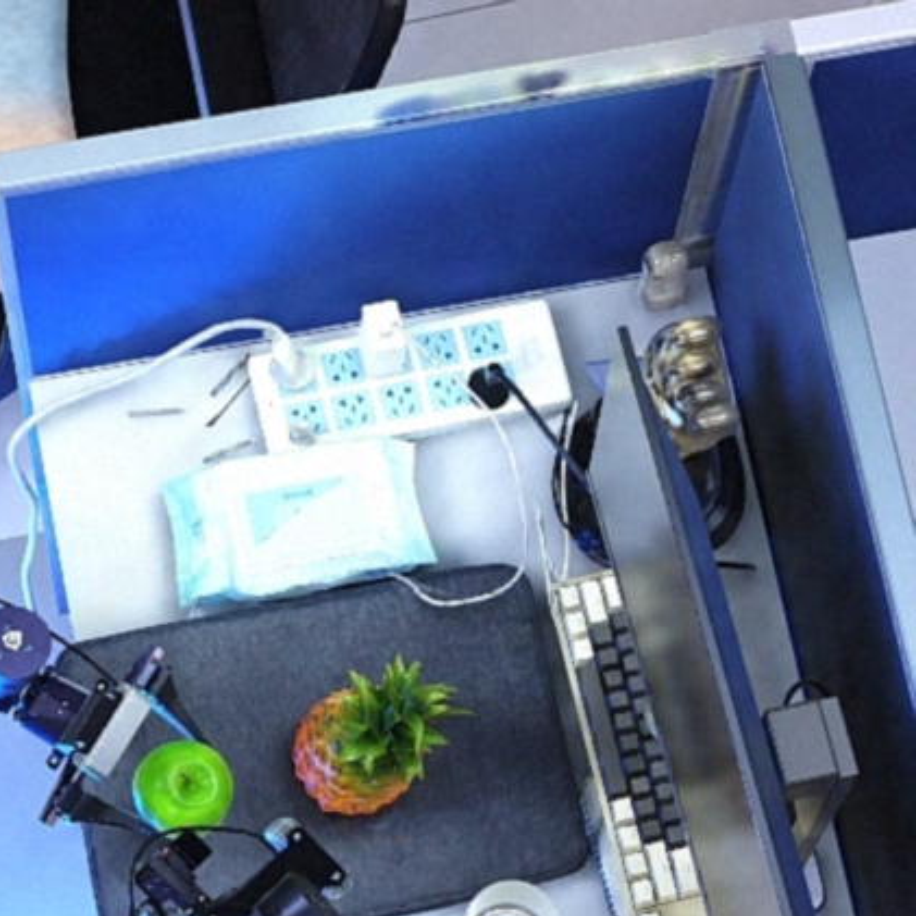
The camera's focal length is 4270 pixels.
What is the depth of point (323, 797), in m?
3.539
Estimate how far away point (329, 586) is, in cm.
364.5
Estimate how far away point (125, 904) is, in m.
3.550
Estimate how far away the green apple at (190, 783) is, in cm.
345.9
